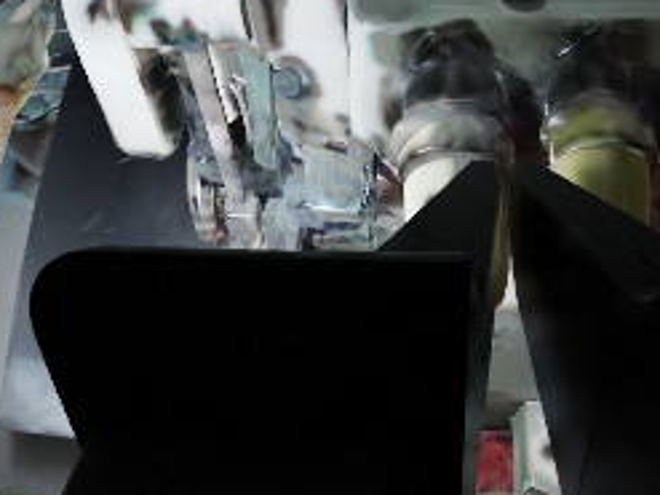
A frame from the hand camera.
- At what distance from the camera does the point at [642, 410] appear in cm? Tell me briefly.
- Roughly 5.4 cm.
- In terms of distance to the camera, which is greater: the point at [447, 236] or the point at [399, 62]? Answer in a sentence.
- The farther one is the point at [399, 62].
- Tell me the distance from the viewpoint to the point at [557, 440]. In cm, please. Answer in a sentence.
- That's 8.2 cm.
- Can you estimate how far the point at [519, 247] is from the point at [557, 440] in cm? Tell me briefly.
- Best guess: 2.9 cm.
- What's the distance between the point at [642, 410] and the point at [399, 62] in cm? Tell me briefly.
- Just about 9.2 cm.
